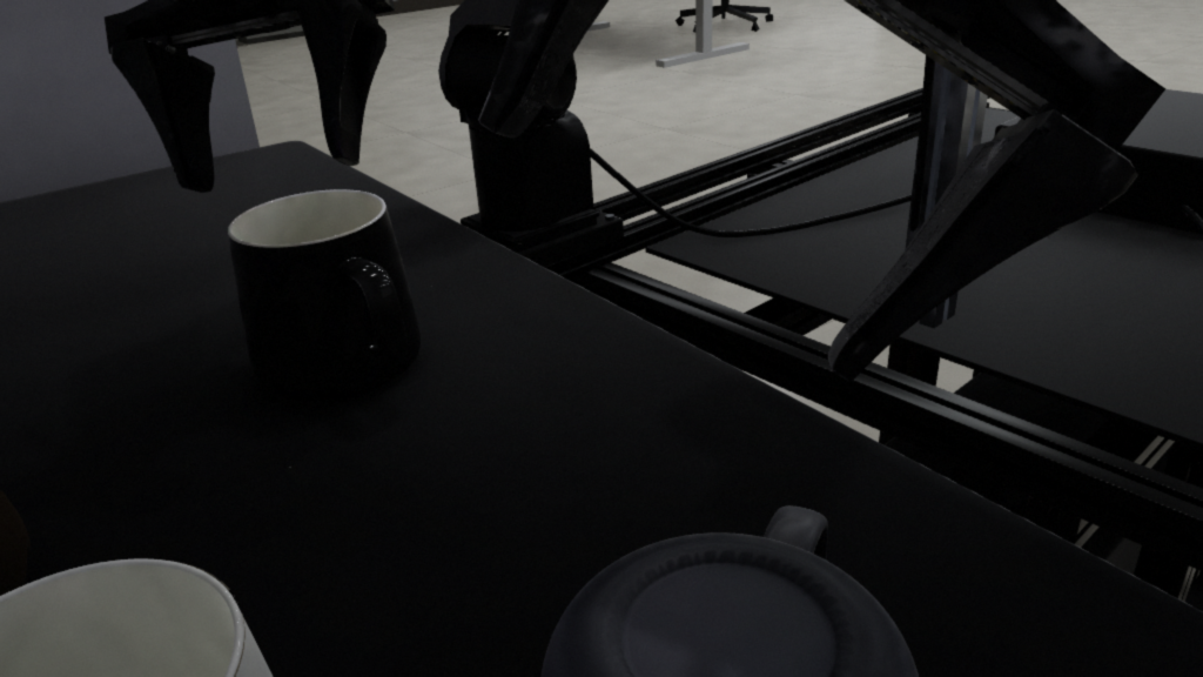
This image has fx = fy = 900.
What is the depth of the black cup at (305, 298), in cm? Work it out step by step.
Real size: about 8.7 cm
Opposite edges: (241, 312), (406, 278)
Apparent size = sqrt((406 - 241)^2 + (312 - 278)^2) = 168 px
Distance from the camera = focal length * real size / apparent size = 900 * 8.7 / 168 = 46.6 cm
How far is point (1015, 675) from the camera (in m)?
0.303
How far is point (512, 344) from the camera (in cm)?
53.0
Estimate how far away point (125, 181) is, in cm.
86.2
